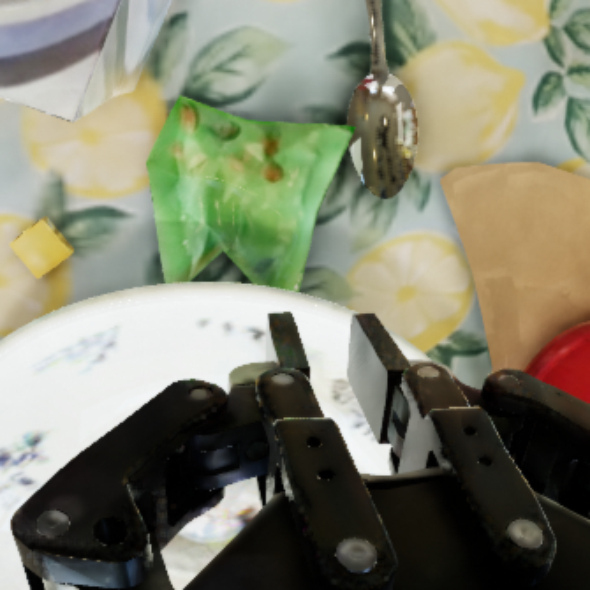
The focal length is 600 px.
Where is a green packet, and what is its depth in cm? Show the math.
Location: (208, 154)
Opposite edges: (149, 185), (316, 215)
Size in the image = √((316 − 149)² + (215 − 185)²) = 170 px
True size ≈ 8.6 cm
Depth = focal length × true size ÷ size in the image = 600 × 8.6 ÷ 170 = 30.4 cm
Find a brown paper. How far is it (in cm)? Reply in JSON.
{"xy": [501, 226], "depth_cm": 30.9}
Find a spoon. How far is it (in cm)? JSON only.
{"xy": [383, 117], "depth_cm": 29.0}
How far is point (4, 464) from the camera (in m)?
0.329
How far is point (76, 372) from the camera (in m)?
0.313
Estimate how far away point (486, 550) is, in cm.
7.7
